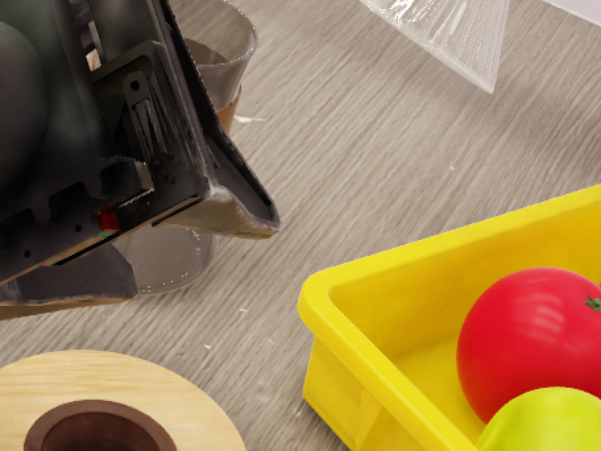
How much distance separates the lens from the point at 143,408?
0.609 meters

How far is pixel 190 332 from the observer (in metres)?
0.694

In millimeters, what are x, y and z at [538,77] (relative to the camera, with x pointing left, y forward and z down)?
(-162, 987, -101)

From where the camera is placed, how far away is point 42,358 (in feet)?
2.023

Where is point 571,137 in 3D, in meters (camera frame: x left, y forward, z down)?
(-0.174, 0.933, -0.056)

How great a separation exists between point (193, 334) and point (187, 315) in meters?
0.013

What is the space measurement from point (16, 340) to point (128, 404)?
3.13 inches

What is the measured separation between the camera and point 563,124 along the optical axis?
94.4cm

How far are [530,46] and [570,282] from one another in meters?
0.383

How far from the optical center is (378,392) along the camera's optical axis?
0.609 metres

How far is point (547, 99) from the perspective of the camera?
3.167 ft

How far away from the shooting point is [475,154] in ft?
2.908

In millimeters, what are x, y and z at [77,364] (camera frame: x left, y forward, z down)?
(93, 619, 58)

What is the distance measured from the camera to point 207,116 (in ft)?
1.589

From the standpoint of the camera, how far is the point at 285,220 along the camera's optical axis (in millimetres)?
783
